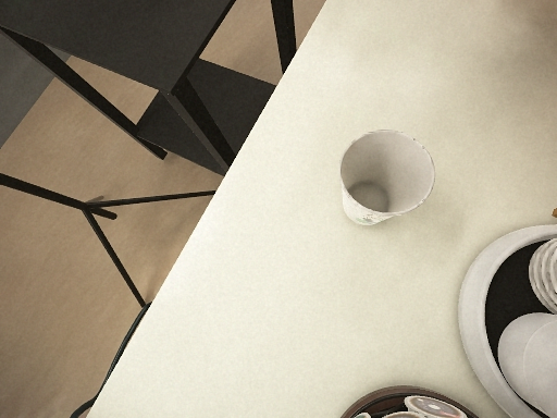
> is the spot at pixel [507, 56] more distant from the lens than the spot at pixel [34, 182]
No
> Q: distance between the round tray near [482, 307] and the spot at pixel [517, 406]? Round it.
About 0.09 m, straight-line.
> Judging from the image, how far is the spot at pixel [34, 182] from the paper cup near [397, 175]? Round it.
Approximately 1.90 m.
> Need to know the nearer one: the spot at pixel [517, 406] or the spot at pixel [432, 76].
The spot at pixel [517, 406] is closer to the camera.
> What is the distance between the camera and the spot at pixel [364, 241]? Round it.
Its depth is about 0.35 m.
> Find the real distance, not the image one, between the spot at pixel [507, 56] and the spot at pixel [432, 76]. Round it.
approx 0.10 m
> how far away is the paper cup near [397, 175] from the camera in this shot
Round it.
Estimated at 0.31 m.
